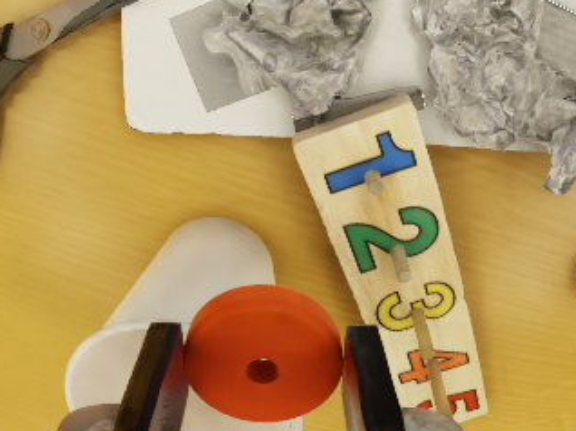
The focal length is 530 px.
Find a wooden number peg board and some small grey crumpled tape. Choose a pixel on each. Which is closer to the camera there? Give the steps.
Wooden number peg board: at (412, 301), depth ≈ 25.6 cm
Small grey crumpled tape: at (292, 53), depth ≈ 21.1 cm
Comparison: 21.1 < 25.6
Answer: small grey crumpled tape
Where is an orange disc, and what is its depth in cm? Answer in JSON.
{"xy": [252, 325], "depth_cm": 11.1}
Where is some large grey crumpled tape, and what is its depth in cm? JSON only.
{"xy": [462, 38], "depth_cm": 21.4}
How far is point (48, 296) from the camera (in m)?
0.290
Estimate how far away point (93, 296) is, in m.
0.288
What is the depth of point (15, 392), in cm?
32.6
